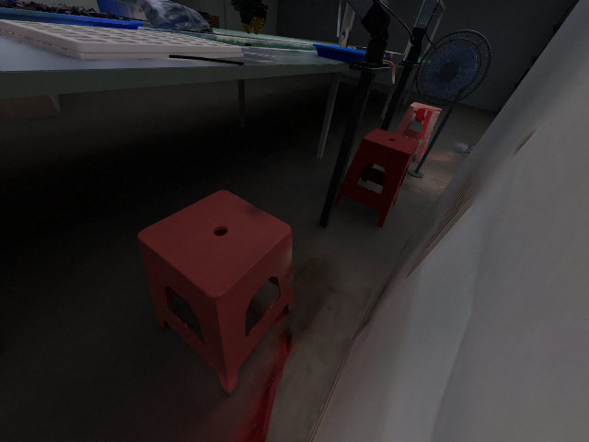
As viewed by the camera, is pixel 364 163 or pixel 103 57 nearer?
pixel 103 57

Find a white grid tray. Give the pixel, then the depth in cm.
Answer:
[158,42], 45.1 cm

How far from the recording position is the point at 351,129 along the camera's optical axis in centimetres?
89.6

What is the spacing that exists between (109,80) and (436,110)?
2.445 m

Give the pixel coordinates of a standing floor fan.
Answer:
(445, 65)

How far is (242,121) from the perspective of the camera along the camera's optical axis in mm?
2214

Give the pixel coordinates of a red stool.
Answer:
(421,112)

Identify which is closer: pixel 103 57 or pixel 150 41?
pixel 103 57

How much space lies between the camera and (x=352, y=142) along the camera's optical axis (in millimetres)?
926

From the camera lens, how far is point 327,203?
1153 millimetres

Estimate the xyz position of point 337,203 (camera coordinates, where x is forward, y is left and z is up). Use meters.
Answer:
(1.411, -0.276, 0.116)

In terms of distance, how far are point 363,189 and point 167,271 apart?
3.582 feet

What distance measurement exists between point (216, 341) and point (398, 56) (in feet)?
6.269

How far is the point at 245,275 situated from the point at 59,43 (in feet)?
1.591

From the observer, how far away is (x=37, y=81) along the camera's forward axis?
268 millimetres

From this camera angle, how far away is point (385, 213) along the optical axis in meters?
1.270

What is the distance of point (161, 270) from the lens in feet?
1.630

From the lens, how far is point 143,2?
97.0 centimetres

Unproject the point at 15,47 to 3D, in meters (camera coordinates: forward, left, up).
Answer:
(0.340, 0.433, 0.269)

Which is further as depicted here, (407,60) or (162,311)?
(407,60)

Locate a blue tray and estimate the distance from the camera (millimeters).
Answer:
[337,53], 949 millimeters
